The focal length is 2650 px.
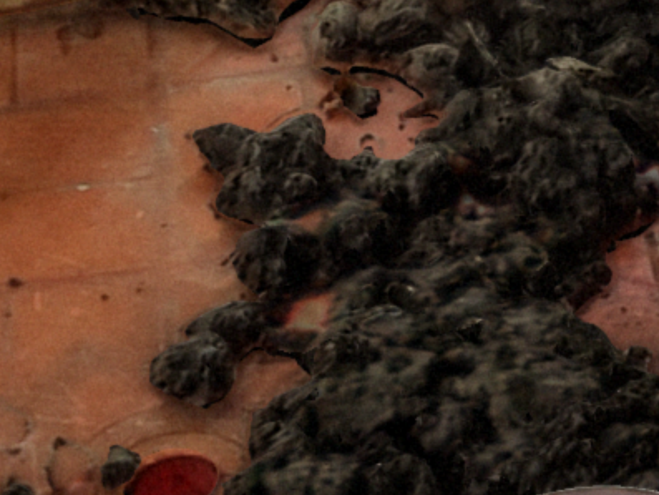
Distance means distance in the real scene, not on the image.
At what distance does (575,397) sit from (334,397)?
0.065 meters

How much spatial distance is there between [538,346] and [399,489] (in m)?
0.060

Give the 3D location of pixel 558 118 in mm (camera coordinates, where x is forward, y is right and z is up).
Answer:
(770, 67, 37)

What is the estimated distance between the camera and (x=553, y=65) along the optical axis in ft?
2.597

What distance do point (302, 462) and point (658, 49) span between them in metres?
0.206

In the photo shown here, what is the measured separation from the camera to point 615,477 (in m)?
0.660

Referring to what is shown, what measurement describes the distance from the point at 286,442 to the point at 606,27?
0.199 m

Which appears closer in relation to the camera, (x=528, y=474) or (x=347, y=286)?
(x=528, y=474)

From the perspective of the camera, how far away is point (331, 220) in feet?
2.501

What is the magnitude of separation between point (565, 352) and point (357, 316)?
0.062 metres

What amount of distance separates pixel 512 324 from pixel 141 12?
236 millimetres

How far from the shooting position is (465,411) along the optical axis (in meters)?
0.686

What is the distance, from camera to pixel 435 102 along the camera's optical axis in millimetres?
819

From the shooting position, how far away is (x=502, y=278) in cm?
73.6

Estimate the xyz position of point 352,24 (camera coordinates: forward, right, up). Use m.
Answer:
(0.850, 0.007, 0.071)

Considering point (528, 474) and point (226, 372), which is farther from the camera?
point (226, 372)

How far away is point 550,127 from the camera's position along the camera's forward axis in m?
0.768

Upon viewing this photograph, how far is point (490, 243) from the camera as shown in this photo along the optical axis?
2.479 feet

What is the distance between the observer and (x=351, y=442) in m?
0.688

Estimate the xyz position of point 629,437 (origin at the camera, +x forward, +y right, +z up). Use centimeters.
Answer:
(66.7, 7.6, -4.8)
